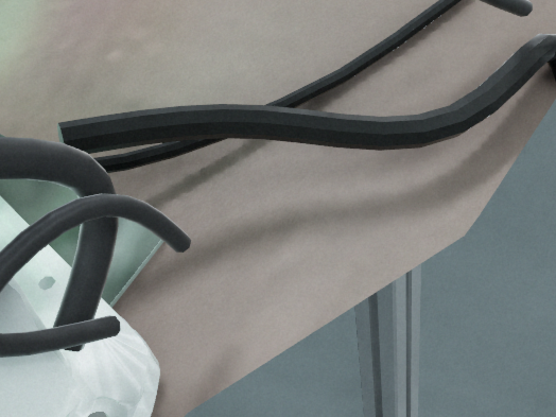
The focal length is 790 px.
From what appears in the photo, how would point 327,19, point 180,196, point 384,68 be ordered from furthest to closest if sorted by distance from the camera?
point 327,19, point 384,68, point 180,196

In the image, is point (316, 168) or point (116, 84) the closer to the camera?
point (316, 168)

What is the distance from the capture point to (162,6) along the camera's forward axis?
38.0 cm

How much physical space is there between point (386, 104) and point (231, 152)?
0.204ft

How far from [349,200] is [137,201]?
96mm

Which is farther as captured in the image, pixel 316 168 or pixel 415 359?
pixel 415 359

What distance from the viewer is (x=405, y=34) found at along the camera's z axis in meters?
0.330

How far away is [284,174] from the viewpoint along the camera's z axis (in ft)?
0.952

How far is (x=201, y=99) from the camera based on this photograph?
327mm

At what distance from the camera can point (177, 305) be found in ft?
0.834

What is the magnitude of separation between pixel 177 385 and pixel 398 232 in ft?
0.290

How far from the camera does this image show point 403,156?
0.289 m

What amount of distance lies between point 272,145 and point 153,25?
10.6 centimetres

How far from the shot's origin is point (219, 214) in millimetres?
280

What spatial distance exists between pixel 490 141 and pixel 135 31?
0.172 m

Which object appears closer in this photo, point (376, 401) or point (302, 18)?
point (302, 18)

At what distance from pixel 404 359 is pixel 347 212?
0.434 meters

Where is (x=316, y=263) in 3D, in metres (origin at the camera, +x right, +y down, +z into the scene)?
(0.013, 0.018, 0.259)

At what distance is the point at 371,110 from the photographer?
1.011ft

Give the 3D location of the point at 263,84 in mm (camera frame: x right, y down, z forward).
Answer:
(-6, -50, 328)

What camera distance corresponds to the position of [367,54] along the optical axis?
323 mm

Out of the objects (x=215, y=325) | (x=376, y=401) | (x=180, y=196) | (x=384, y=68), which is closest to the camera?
(x=215, y=325)

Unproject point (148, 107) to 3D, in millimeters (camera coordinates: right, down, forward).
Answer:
(-54, -41, 328)
